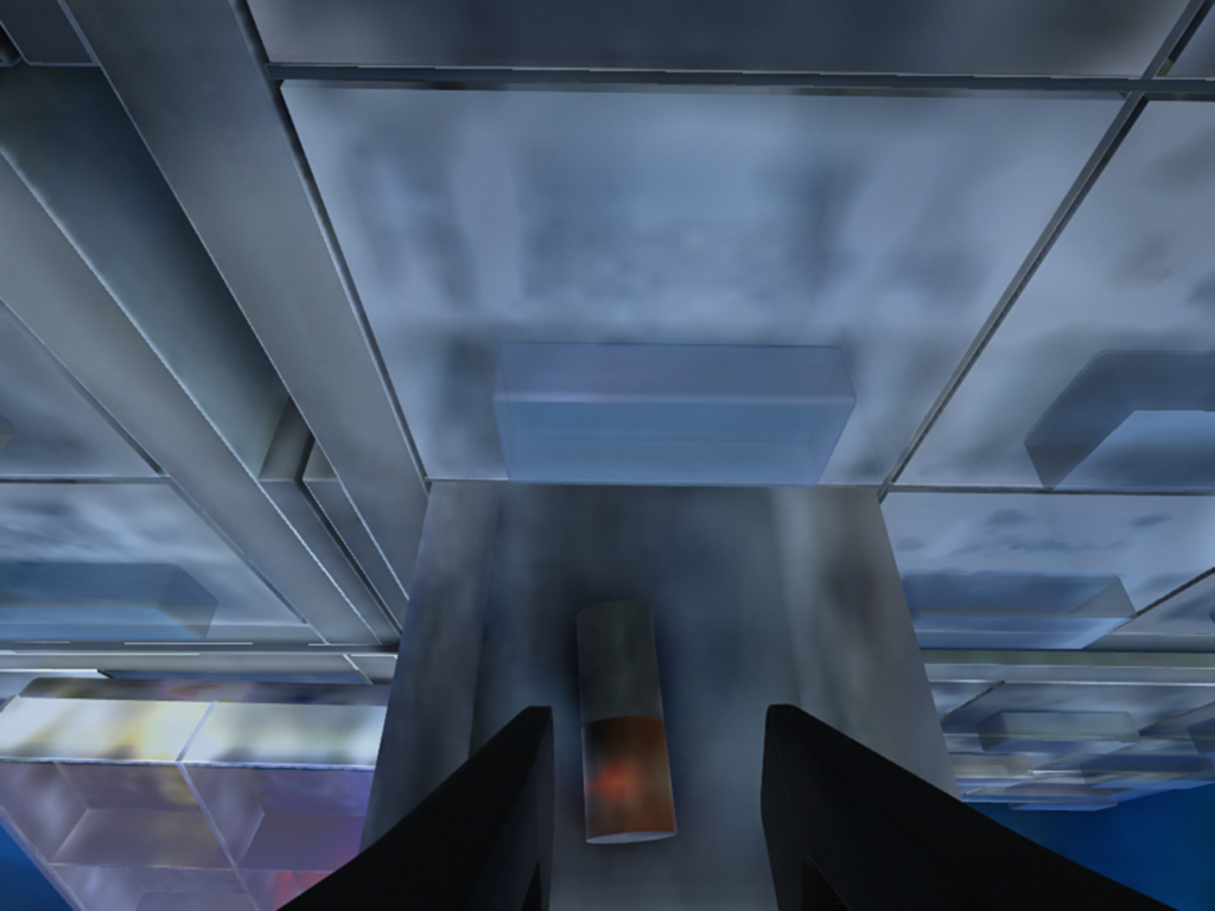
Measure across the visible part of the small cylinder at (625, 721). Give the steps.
Physical size ≈ 1.3 cm
Opposite edges: (581, 725), (663, 718)
Size in the image = √((663 - 581)² + (725 - 718)²) = 82 px
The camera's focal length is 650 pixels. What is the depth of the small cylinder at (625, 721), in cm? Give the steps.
Distance = focal length × physical size / size in the image = 650 × 1.3 / 82 = 10.3 cm
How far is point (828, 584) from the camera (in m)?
0.107
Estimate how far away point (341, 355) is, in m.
0.068
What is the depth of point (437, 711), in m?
0.093
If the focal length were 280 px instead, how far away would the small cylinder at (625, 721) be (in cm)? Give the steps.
Distance = focal length × physical size / size in the image = 280 × 1.3 / 82 = 4.4 cm
